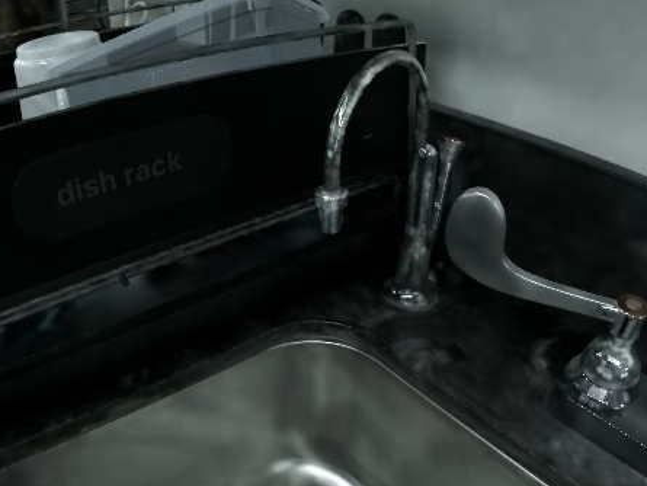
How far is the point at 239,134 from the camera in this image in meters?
0.274

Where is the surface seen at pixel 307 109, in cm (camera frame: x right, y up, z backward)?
(-0.8, 7.3, -29.6)

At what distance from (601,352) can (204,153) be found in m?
0.223

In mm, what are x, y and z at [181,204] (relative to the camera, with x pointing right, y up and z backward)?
(-71, 19, -268)

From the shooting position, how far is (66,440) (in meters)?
0.261

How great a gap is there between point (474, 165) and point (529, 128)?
4.6 cm

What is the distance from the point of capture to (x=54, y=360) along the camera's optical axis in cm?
23.9

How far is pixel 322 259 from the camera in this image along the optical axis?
341 millimetres

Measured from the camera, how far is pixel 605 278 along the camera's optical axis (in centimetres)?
30.8

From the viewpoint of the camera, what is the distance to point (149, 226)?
0.260 meters

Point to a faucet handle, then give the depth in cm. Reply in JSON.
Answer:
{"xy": [487, 229], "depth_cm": 25.0}

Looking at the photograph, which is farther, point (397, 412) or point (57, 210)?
point (397, 412)

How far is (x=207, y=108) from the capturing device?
25.6cm

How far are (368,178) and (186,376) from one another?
0.541ft

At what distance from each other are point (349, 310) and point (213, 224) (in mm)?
111

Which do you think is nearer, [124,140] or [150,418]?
[124,140]

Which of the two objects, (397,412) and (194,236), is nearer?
(194,236)

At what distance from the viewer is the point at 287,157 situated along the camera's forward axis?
11.83 inches
